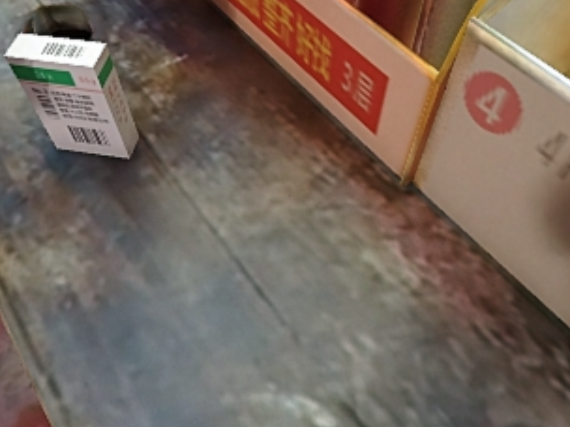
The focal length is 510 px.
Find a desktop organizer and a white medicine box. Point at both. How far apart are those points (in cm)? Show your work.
Desktop organizer: at (287, 14), depth: about 34.2 cm
White medicine box: at (79, 81), depth: about 28.7 cm
Gap across the image: about 13.3 cm
Depth gap = 34.2 - 28.7 = 5.5 cm
Straight-line distance = sqrt(gap across the image^2 + depth gap^2) = sqrt(13.3^2 + 5.5^2) = 14.4 cm
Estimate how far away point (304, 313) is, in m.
0.283
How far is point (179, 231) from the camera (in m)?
0.312
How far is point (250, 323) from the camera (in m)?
0.280
